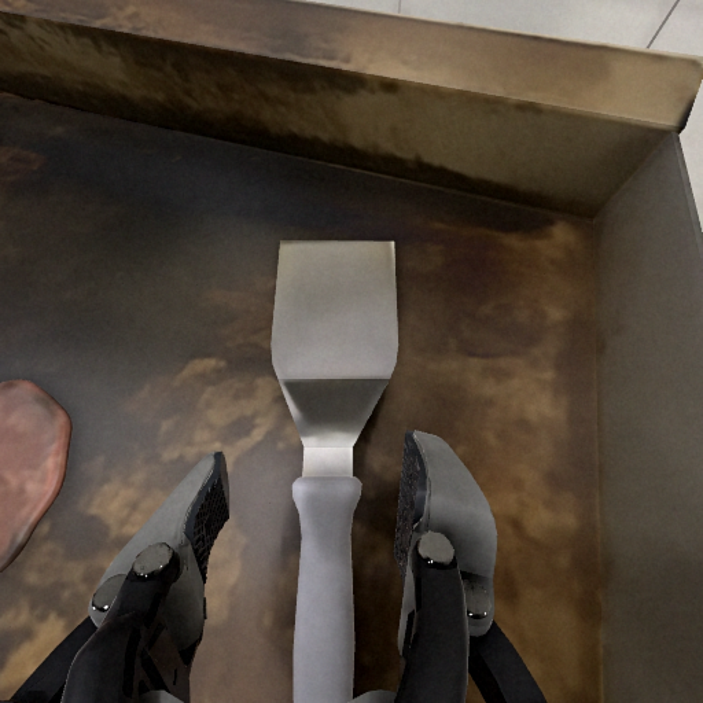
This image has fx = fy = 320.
the white handled metal spatula at column 315, row 291 camera depth	26.5 cm.
true distance the white handled metal spatula at column 315, row 291 to the spot at pixel column 585, row 51	27.5 cm.
the spot at pixel column 486, row 581 vs the spot at pixel column 652, row 232 farther	The spot at pixel column 652, row 232.
the spot at pixel column 630, row 276-the spot at pixel column 131, row 50 closer to camera	The spot at pixel column 630, row 276.
the spot at pixel column 486, row 581 to the spot at pixel column 113, row 566 dist	9.4 cm.
